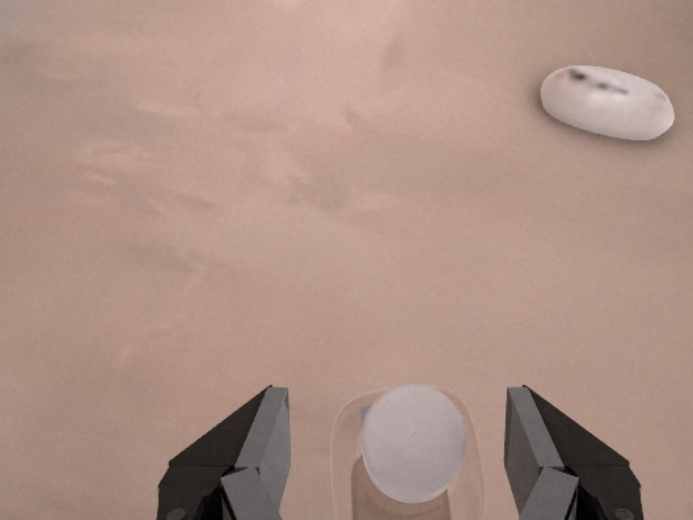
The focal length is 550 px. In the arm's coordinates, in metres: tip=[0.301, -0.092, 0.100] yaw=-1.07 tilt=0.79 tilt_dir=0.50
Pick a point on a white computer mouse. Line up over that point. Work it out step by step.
White computer mouse: at (575, 106)
Where the gripper would land: (393, 485)
Offset right in the image ≈ 0.165 m
Offset up in the image ≈ 0.305 m
Image right, in the arm's axes = (cos(yaw), sin(yaw)) = (cos(-1.07), sin(-1.07)) = (0.480, -0.877)
Image up, in the arm's axes = (-sin(yaw), cos(yaw)) = (0.877, 0.480)
Move = offset right · image right + offset up · image up = 0.165 · (0.480, -0.877) + 0.305 · (0.877, 0.480) = (0.347, 0.002) m
Goal = tip + move = (0.301, -0.092) + (0.347, 0.002) = (0.648, -0.090) m
Distance to move = √(0.347² + 0.002²) = 0.347 m
Lined up before the move (within 0.02 m)? 0.347 ≥ 0.02, so no
